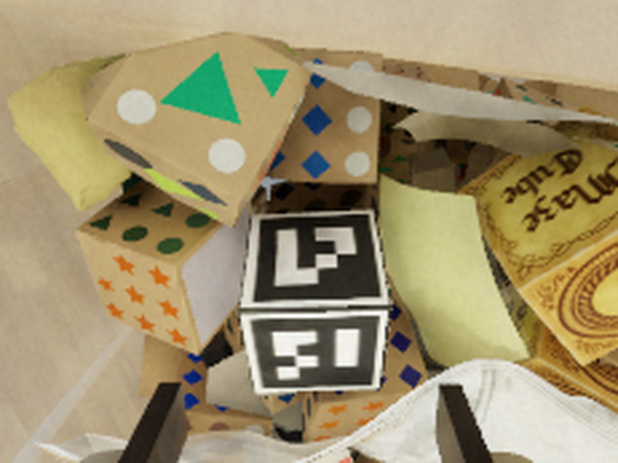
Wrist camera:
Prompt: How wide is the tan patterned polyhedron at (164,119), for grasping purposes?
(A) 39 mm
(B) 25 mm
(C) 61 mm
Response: C

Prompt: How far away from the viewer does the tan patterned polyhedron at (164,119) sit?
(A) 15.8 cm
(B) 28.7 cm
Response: A

